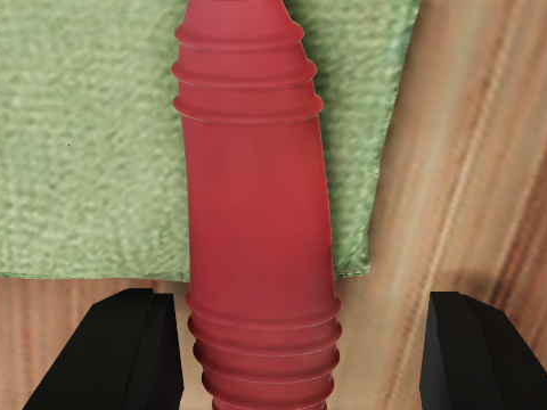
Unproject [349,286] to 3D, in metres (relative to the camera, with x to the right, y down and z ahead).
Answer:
(0.013, 0.015, 0.151)

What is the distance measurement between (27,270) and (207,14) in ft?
0.176

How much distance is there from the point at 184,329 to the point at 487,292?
5.6 centimetres

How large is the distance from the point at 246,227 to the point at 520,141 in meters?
0.046

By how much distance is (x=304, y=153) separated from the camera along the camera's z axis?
114mm

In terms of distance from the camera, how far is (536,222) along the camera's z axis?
0.142 meters

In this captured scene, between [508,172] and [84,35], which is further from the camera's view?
[508,172]

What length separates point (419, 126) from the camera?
132 mm

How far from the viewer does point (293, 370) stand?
0.434ft

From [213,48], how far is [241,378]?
0.181 feet

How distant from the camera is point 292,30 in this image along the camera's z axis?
104 mm

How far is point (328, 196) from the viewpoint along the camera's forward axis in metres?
0.126

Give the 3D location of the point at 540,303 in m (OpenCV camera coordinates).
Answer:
(0.049, 0.018, 0.153)

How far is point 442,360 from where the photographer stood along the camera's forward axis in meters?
0.118

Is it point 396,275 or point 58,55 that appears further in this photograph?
point 396,275

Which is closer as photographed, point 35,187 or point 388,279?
point 35,187

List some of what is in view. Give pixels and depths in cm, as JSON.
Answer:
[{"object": "toddler fork", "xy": [241, 338], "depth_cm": 13.1}]

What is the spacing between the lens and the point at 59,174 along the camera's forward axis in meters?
0.125
